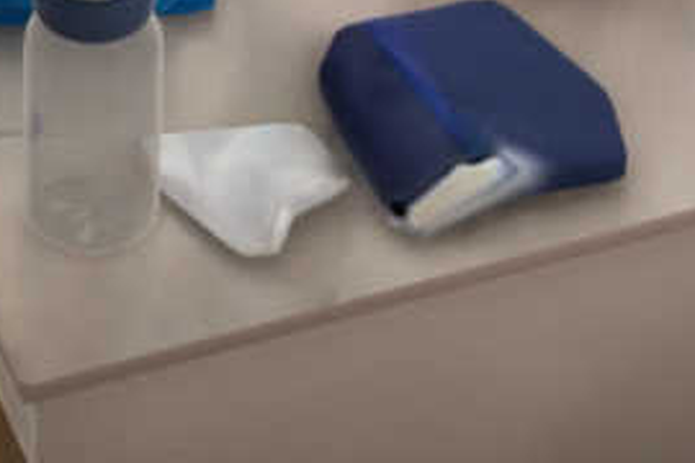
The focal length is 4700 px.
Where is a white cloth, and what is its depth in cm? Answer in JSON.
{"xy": [245, 207], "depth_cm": 293.3}
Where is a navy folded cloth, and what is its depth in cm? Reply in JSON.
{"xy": [400, 114], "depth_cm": 298.8}
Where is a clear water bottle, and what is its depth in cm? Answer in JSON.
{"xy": [70, 196], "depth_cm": 288.7}
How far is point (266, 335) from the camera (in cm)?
290.2
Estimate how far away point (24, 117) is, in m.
3.013
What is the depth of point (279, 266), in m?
2.932
